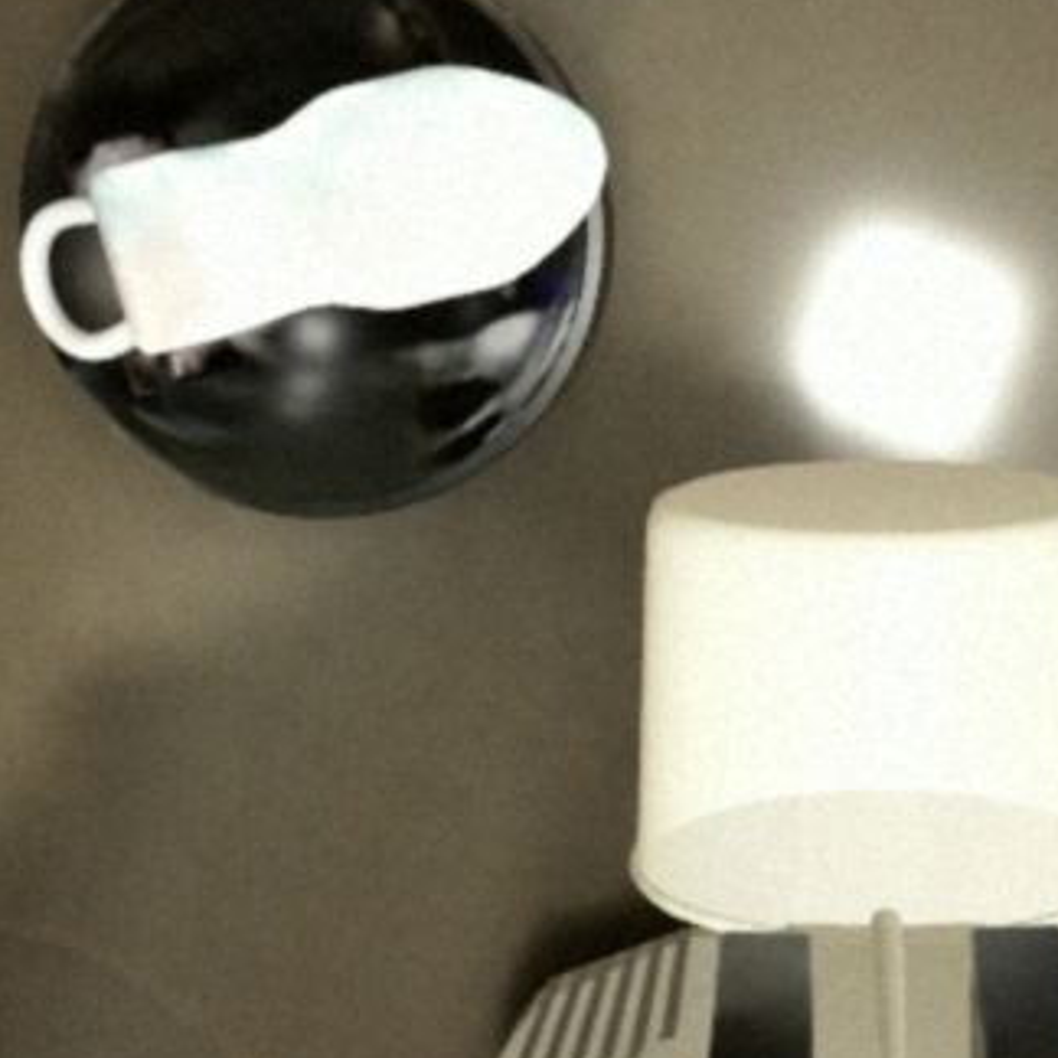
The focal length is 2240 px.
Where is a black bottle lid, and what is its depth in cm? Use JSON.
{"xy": [256, 128], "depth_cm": 34.6}
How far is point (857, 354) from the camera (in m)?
0.398
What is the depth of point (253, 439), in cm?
36.4
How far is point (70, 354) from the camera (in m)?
0.359
